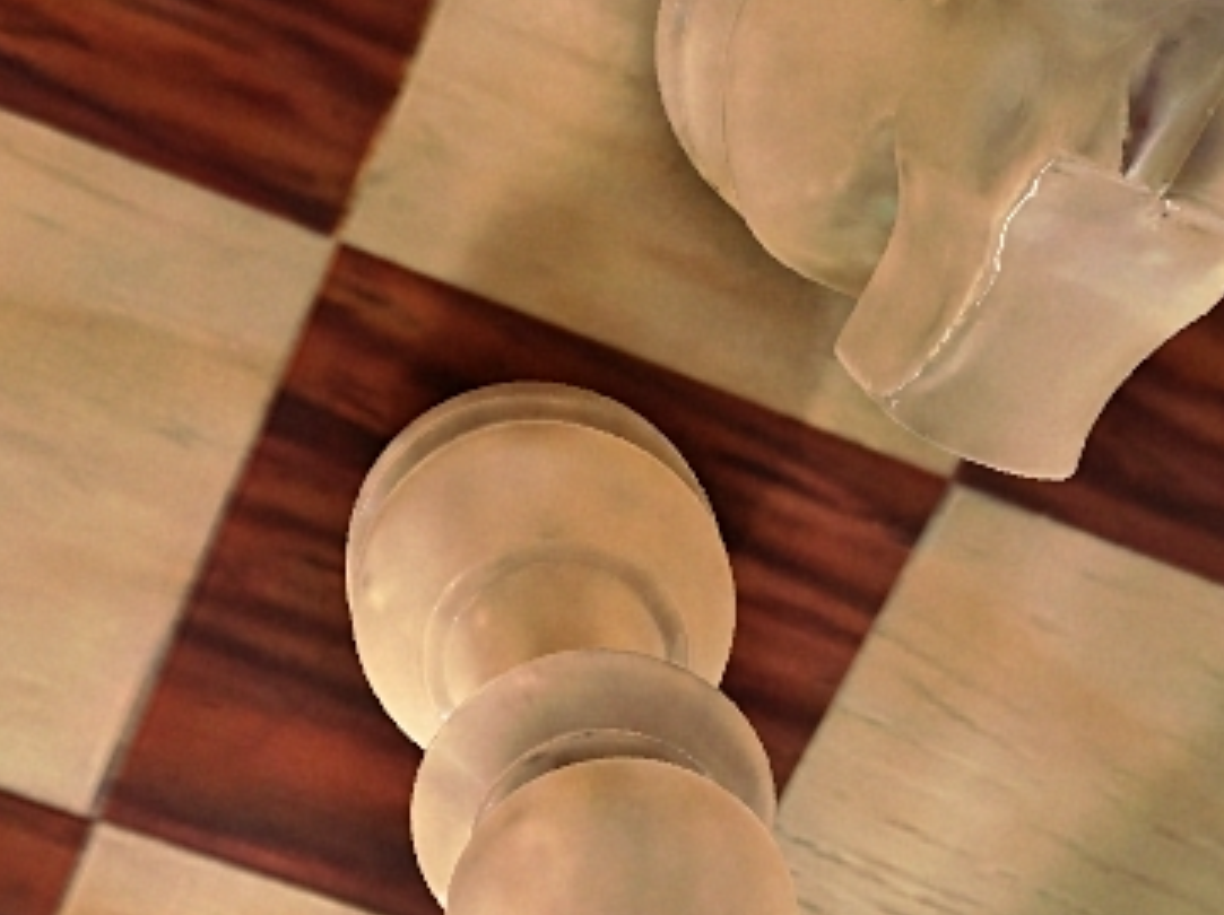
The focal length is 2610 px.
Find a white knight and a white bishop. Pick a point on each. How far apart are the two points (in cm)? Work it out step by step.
White knight: pixel (981, 201), depth ≈ 8.0 cm
White bishop: pixel (608, 903), depth ≈ 8.2 cm
Gap in the image plane ≈ 2.4 cm
Depth gap = 8.2 - 8.0 = 0.2 cm
Total distance = √(gap in the image plane² + depth gap²) = √(2.4² + 0.2²) = 2.4 cm
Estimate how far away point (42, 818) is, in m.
0.124
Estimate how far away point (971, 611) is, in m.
0.121
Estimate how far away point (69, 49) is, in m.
0.108
